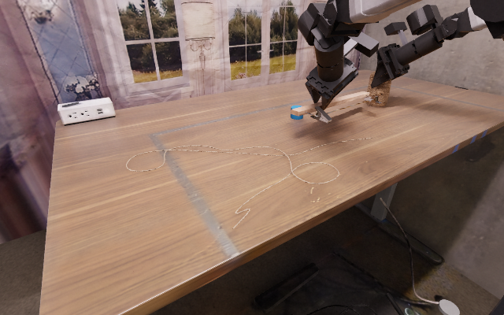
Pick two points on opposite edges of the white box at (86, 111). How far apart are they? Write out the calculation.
Real size ≈ 6.9 cm
Edges: (85, 100), (88, 122)
Apparent size = √((88 - 85)² + (122 - 100)²) = 22 px
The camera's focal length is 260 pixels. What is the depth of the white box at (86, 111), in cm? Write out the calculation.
Depth = focal length · real size / apparent size = 260 · 6.9 / 22 = 81.5 cm
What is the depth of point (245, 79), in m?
1.092
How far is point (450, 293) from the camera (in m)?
1.221
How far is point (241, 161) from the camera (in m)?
0.569
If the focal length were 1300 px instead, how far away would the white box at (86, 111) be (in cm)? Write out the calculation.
Depth = focal length · real size / apparent size = 1300 · 6.9 / 22 = 407.7 cm
